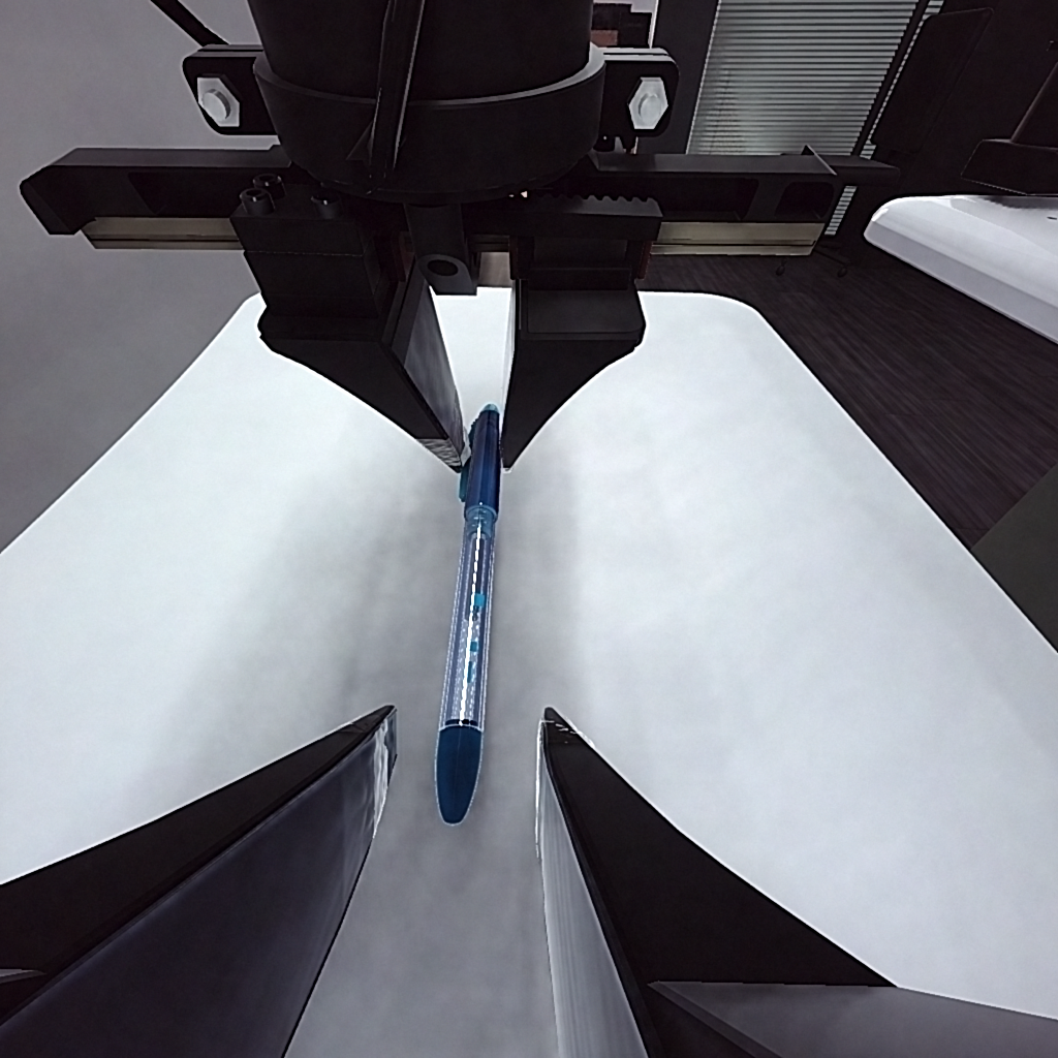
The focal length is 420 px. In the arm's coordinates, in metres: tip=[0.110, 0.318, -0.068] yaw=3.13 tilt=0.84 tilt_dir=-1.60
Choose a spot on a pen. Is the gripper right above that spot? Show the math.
Pen: pixel (471, 664)
Going straight down, the gripper lands at: (473, 741)
Gap right in the picture ~ -0.002 m
Gap up in the picture ~ 0.017 m
Picture right, in the arm's axes = (cos(yaw), sin(yaw)) = (cos(3.13), sin(3.13)) = (-1.000, 0.012)
Picture up, in the arm's axes = (-sin(yaw), cos(yaw)) = (-0.012, -1.000)
Move = gap right * picture right + gap up * picture up = -0.002 * (-1.000, 0.012) + 0.017 * (-0.012, -1.000) = (0.002, -0.017) m
Target = tip + move = (0.110, 0.318) + (0.002, -0.017) = (0.112, 0.301) m
Distance to move = sqrt(0.002**2 + (-0.017)**2) = 0.017 m
Lined up (within 0.02 m)? 0.017 < 0.02, so yes
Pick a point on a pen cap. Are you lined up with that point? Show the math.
Pen cap: pixel (475, 477)
Going straight down, the gripper lands at: (473, 741)
Gap right in the picture ~ -0.007 m
Gap up in the picture ~ 0.086 m
Picture right, in the arm's axes = (cos(yaw), sin(yaw)) = (cos(3.13), sin(3.13)) = (-1.000, 0.012)
Picture up, in the arm's axes = (-sin(yaw), cos(yaw)) = (-0.012, -1.000)
Move = gap right * picture right + gap up * picture up = -0.007 * (-1.000, 0.012) + 0.086 * (-0.012, -1.000) = (0.006, -0.086) m
Target = tip + move = (0.110, 0.318) + (0.006, -0.086) = (0.116, 0.232) m
Distance to move = sqrt(0.006**2 + (-0.086)**2) = 0.086 m
Lined up (within 0.02 m)? 0.086 >= 0.02, so no
